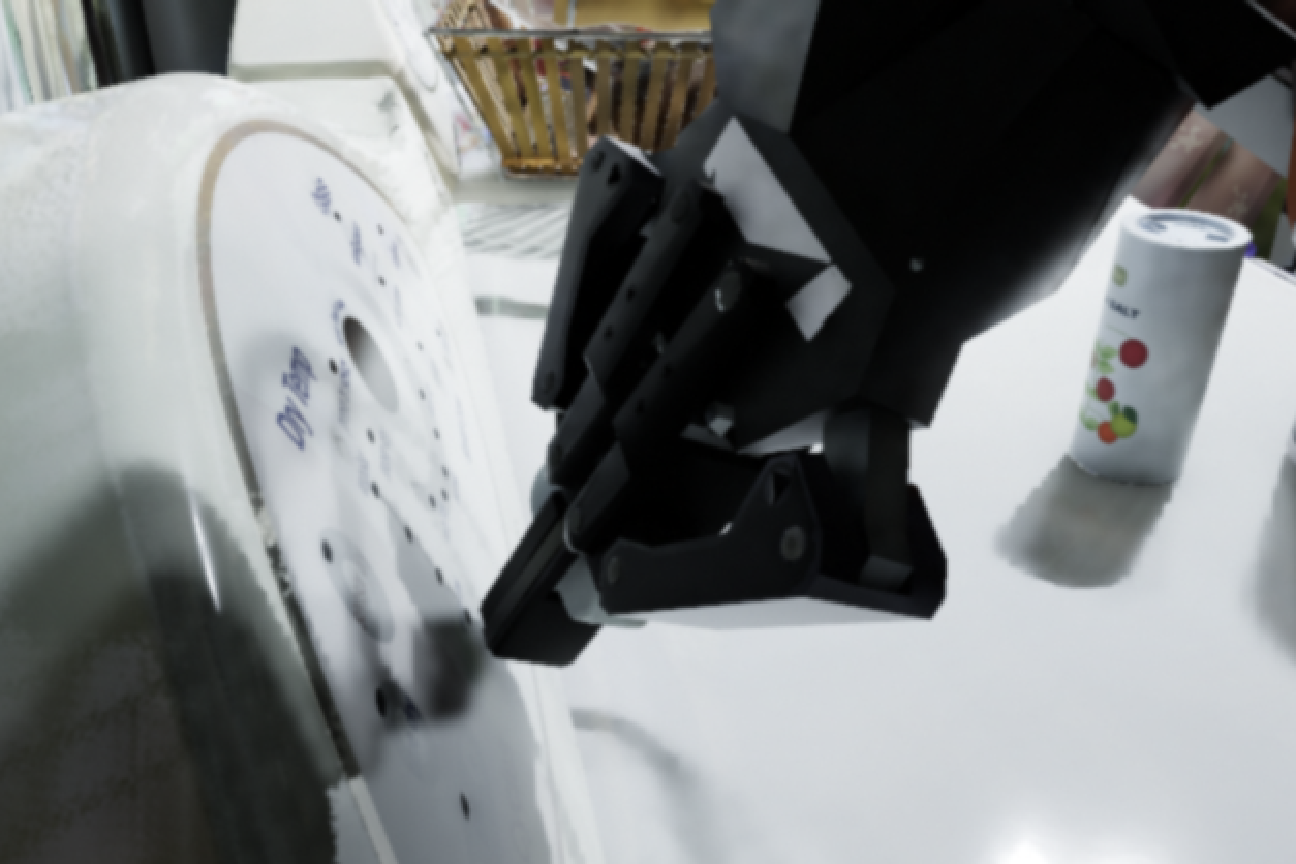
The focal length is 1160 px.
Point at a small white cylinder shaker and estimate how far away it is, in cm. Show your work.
Position in the image: (1146, 354)
Opposite edges: (1122, 483), (1190, 211)
Size in pixels = √((1190 - 1122)² + (483 - 211)²) = 280 px
Real size ≈ 9.8 cm
Depth = focal length · real size / size in pixels = 1160 · 9.8 / 280 = 40.6 cm
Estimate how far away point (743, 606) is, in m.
0.18
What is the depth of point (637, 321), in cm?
21.1
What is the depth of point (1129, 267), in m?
0.40
